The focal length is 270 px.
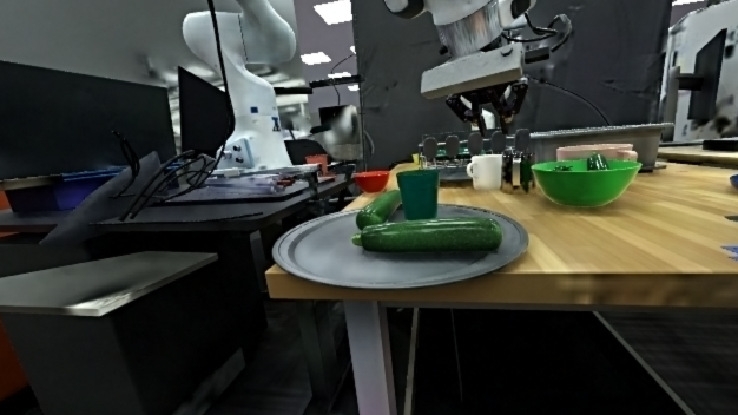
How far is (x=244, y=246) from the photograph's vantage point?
48.09 inches

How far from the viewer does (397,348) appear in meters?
1.15

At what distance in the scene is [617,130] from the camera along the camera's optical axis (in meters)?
0.62

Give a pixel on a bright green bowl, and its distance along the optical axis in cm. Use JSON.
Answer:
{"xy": [591, 183], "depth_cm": 39.8}

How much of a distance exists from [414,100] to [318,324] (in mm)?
1490

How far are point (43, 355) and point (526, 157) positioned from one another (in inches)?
55.73

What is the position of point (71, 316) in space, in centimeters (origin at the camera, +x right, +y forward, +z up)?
(-78.9, 76.5, -29.0)

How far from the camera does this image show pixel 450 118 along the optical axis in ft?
5.69

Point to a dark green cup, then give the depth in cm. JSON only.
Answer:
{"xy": [412, 182], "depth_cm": 42.9}

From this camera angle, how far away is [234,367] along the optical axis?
3.613 ft

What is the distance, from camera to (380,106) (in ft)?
5.96

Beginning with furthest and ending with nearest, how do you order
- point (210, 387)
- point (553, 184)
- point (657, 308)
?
point (210, 387)
point (553, 184)
point (657, 308)

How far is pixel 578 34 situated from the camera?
4.806ft

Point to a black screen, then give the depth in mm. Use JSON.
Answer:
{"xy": [47, 116], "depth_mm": 788}

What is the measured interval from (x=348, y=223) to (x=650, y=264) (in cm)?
39.7

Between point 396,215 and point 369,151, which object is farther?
point 369,151

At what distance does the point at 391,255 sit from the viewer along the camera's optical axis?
335 mm

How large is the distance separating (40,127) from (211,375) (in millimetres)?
918

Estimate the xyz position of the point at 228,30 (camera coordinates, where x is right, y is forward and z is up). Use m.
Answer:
(-0.326, 0.640, 0.417)

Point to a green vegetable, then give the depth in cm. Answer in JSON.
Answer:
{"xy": [480, 235], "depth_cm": 28.8}

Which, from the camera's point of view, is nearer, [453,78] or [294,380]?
[453,78]
